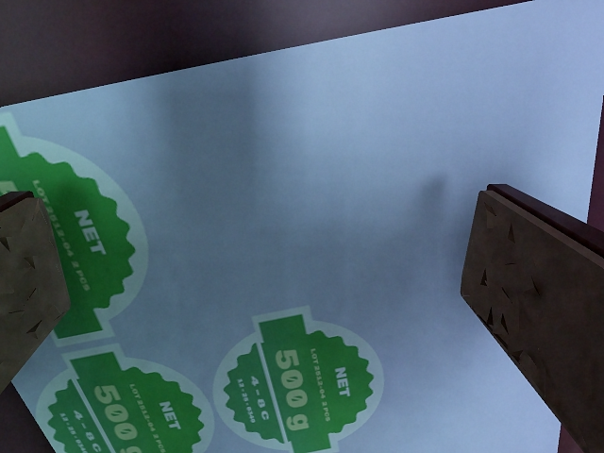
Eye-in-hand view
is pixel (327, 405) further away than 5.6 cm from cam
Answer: Yes
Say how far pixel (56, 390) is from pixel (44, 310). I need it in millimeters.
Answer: ~59 mm
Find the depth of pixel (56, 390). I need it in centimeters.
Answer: ~11.0 cm
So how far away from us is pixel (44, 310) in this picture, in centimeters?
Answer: ~6.6 cm
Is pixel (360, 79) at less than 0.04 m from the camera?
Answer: No
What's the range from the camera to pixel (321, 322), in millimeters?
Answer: ~107 mm
